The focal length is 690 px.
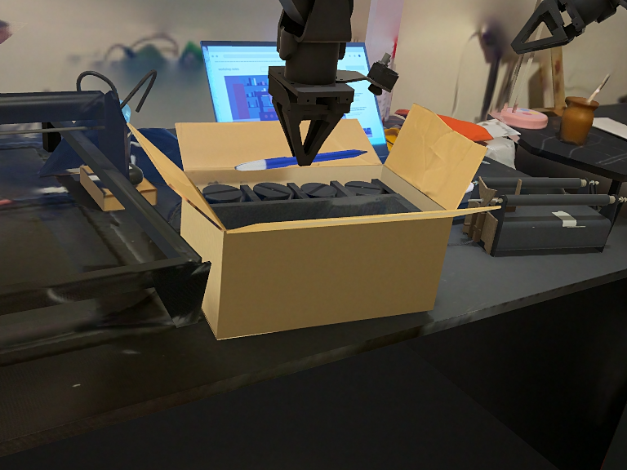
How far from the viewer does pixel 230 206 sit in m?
0.813

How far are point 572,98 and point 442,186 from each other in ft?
3.287

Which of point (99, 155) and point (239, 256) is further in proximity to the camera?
point (99, 155)

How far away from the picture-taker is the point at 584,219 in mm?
1074

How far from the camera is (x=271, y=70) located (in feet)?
2.524

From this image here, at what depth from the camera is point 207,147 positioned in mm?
882

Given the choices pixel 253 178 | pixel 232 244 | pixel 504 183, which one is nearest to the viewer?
pixel 232 244

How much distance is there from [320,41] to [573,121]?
1.160 m

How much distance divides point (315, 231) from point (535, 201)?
42.9 cm

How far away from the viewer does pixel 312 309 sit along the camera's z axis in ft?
2.600

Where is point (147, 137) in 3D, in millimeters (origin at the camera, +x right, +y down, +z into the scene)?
(-285, -167, 1176)

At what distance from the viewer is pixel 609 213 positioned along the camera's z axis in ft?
3.557

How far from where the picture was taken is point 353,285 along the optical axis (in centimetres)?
80.2

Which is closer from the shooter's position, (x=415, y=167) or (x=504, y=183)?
(x=415, y=167)

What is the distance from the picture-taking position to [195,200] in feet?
2.333

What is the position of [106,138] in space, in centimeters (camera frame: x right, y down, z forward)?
(-30.2, -14.1, 100.1)

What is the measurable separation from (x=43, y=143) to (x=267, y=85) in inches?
16.32
